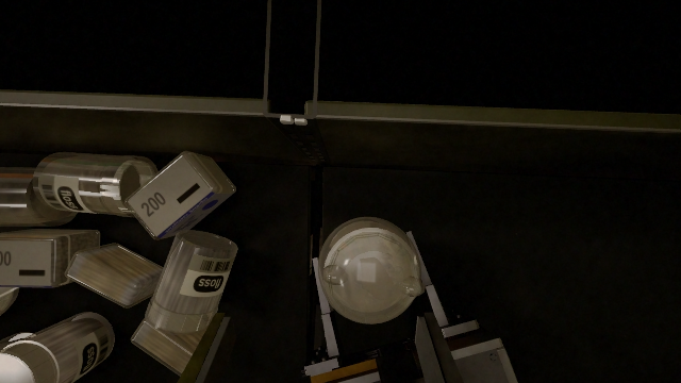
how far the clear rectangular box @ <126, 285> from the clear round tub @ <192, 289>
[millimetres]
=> 68 millimetres
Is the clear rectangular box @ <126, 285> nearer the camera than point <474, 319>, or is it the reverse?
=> point <474, 319>
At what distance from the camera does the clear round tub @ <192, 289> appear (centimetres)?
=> 25.8 centimetres
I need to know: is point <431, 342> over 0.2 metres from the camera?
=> no
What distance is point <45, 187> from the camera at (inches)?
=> 10.3 inches
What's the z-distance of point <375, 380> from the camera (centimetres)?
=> 19.5 centimetres
